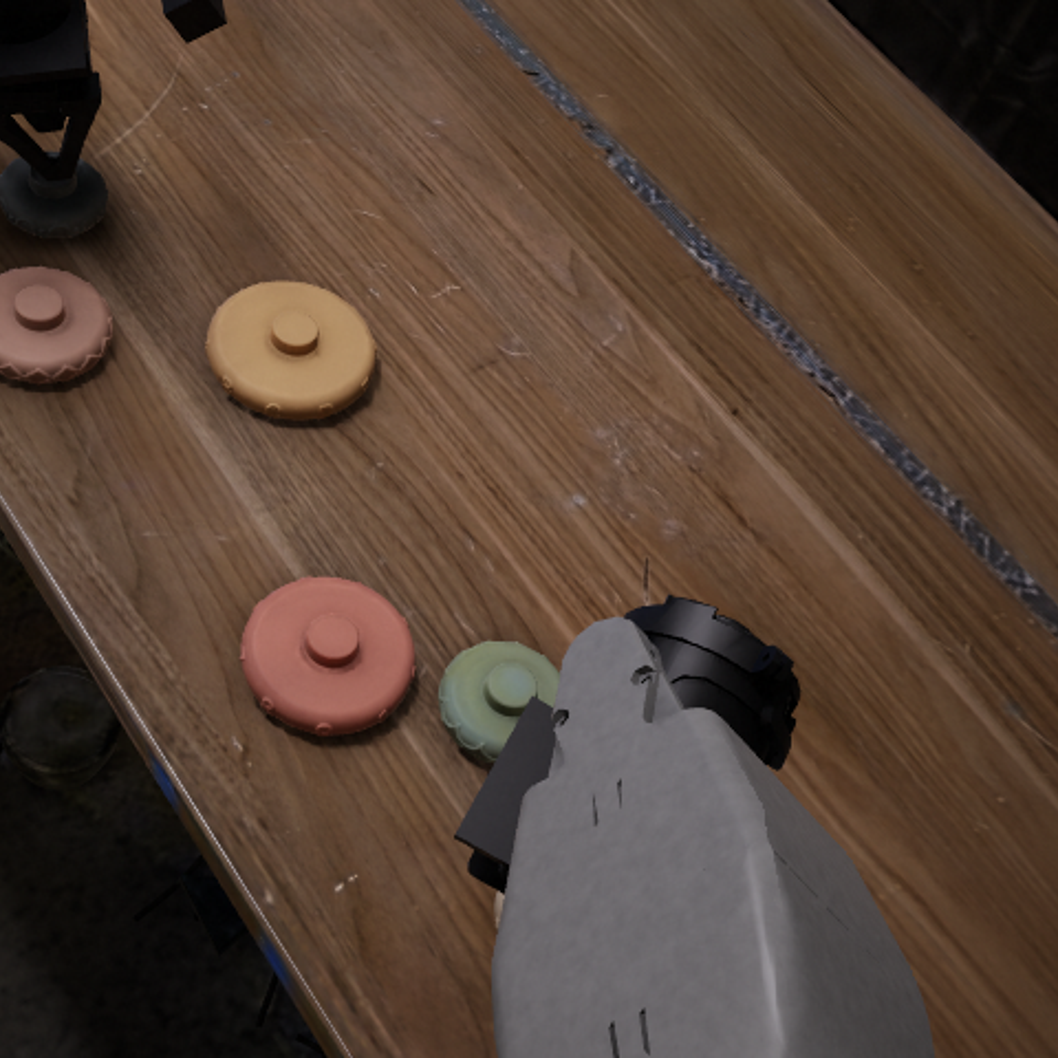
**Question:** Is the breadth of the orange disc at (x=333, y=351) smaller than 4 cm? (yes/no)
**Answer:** no

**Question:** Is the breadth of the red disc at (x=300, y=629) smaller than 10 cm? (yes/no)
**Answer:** yes

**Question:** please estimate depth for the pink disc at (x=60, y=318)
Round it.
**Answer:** Depth: 87 cm.

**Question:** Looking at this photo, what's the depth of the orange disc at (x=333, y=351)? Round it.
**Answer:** That's 90 cm.

